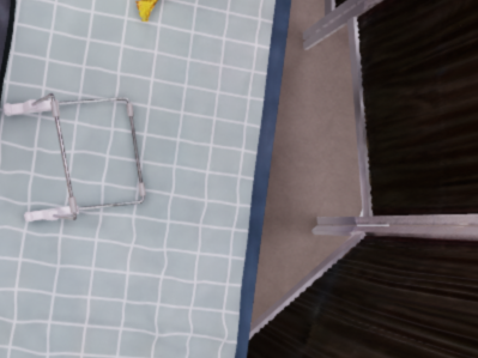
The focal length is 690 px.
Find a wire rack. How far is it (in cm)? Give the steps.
Position in the image: (47, 104)
Edge pixels: (66, 100), (87, 209)
Span in pixels = √((87 − 66)² + (209 − 100)²) = 111 px
True span ≈ 14.6 cm
Depth = focal length × true span / span in pixels = 690 × 14.6 / 111 = 90.8 cm
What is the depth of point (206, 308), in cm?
96.0
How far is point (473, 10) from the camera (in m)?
1.151
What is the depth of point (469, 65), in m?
1.174
